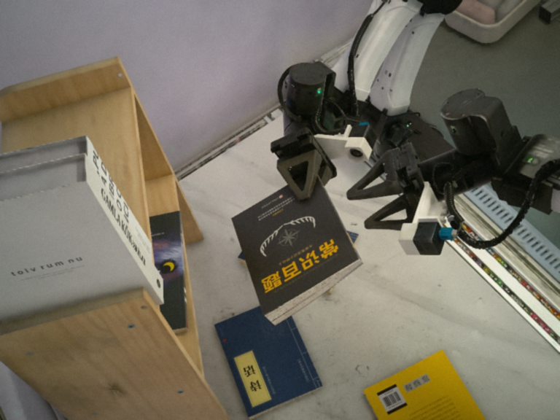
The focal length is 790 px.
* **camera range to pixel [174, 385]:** 109cm
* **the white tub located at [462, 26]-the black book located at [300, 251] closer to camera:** The black book
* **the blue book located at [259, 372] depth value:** 131cm
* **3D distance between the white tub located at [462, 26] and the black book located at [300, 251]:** 80cm
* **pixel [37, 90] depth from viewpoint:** 112cm
